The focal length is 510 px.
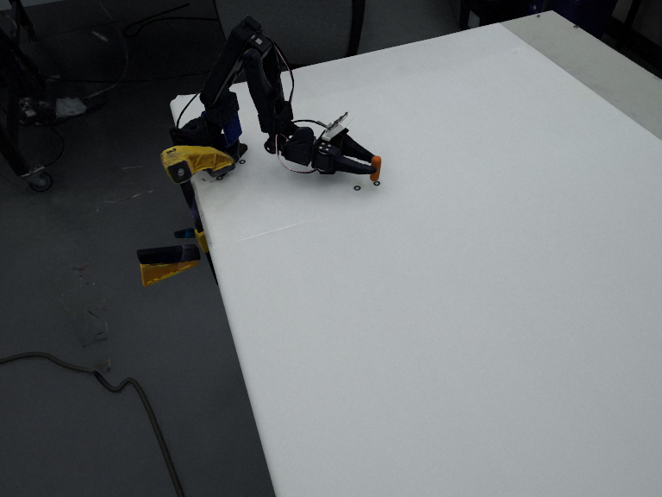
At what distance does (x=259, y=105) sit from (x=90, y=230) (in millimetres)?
1634

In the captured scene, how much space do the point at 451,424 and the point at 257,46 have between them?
0.541 meters

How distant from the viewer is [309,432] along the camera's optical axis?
0.548 m

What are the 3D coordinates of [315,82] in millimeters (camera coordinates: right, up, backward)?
(-32, 336, -1024)

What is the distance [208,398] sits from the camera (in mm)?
1580

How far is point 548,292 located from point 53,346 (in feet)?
5.470

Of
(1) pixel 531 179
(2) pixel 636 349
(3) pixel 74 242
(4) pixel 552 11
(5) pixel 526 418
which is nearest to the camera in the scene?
(5) pixel 526 418

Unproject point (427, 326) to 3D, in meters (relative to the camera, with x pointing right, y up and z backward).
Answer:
(0.120, -0.097, -0.629)

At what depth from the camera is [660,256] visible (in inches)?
26.88

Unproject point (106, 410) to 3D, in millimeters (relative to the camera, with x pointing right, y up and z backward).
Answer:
(-698, -503, -1571)

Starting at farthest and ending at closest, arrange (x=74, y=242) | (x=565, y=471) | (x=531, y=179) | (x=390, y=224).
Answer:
1. (x=74, y=242)
2. (x=531, y=179)
3. (x=390, y=224)
4. (x=565, y=471)

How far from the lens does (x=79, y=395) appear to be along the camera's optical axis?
1609mm

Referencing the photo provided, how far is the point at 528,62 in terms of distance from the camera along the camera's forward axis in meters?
1.031

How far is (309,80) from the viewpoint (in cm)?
102.9

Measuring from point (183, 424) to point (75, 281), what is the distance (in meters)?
0.774

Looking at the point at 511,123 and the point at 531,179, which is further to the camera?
the point at 511,123

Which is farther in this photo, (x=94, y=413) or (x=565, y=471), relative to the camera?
(x=94, y=413)

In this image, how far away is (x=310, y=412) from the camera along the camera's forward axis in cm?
56.4

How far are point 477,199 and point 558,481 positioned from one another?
1.344ft

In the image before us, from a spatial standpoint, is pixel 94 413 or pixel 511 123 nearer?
pixel 511 123

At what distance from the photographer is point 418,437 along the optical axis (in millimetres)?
539

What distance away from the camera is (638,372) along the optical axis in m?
0.575

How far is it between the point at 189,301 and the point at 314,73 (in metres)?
1.075
